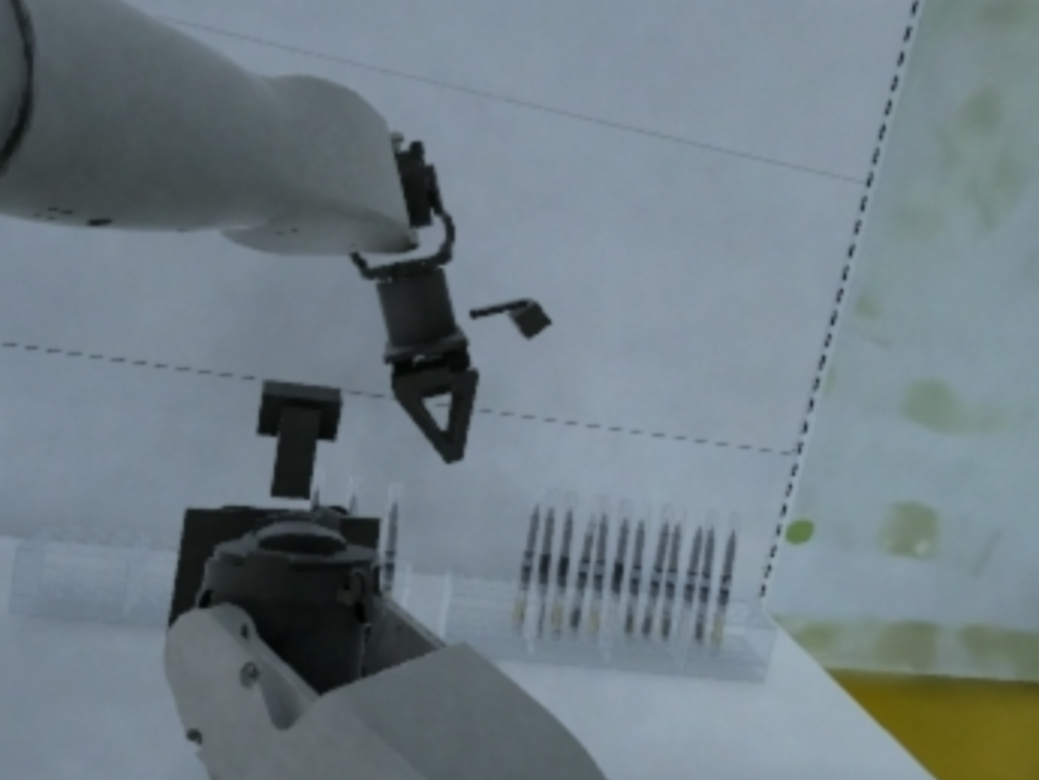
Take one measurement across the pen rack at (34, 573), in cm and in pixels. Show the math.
Physical size ≈ 7.1 cm
Opposite edges: (90, 619), (99, 527)
Apparent size = √((99 − 90)² + (619 − 527)²) = 92 px
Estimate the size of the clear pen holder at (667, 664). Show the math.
Physical size ≈ 31.0 cm
Opposite edges: (440, 609), (773, 646)
Apparent size = √((773 − 440)² + (646 − 609)²) = 335 px
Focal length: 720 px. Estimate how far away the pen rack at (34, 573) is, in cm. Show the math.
Distance from the camera = focal length × physical size / apparent size = 720 × 7.1 / 92 = 55.6 cm
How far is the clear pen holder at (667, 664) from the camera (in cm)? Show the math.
Distance from the camera = focal length × physical size / apparent size = 720 × 31.0 / 335 = 66.6 cm
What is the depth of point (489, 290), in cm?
71.3
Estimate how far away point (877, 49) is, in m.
0.737
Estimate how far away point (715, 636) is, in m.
0.688
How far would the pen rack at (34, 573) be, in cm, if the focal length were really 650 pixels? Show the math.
Distance from the camera = focal length × physical size / apparent size = 650 × 7.1 / 92 = 50.2 cm
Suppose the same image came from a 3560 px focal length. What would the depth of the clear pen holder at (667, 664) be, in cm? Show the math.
Distance from the camera = focal length × physical size / apparent size = 3560 × 31.0 / 335 = 329.4 cm
